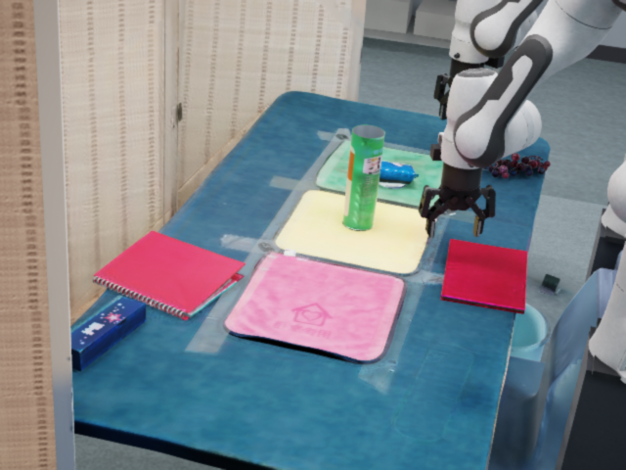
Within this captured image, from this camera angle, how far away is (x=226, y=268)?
186.9 centimetres

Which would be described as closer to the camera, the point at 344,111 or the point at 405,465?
the point at 405,465

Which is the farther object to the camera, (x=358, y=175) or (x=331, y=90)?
(x=331, y=90)

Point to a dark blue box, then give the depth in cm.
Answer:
[111, 324], 167.2 cm

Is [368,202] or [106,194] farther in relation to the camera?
[106,194]

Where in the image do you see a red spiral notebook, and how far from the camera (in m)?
[170, 275], 1.848 m

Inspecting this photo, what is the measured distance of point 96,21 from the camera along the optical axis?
2.06m

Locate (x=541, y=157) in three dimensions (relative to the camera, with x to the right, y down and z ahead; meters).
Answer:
(0.561, -0.191, 2.478)

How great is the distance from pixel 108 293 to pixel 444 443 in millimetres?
672

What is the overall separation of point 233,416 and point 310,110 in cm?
124.6

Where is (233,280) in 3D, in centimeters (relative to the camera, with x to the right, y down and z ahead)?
(-14.8, 8.4, 186.9)

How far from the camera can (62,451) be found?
4.805 ft

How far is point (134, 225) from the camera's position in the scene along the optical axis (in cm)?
233.5

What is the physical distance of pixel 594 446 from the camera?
1791mm

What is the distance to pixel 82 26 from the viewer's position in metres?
2.05

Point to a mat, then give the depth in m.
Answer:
(404, 220), 2.132 m

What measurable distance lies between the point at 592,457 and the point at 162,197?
3.653ft

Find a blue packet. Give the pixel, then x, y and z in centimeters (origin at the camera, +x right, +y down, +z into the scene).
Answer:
(393,171), at (17.9, -14.0, 224.2)

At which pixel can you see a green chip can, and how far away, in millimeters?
[362, 136], 2041 millimeters

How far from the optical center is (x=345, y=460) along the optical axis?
1481mm

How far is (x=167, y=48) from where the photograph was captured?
216.5 centimetres

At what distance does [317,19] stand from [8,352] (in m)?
1.54
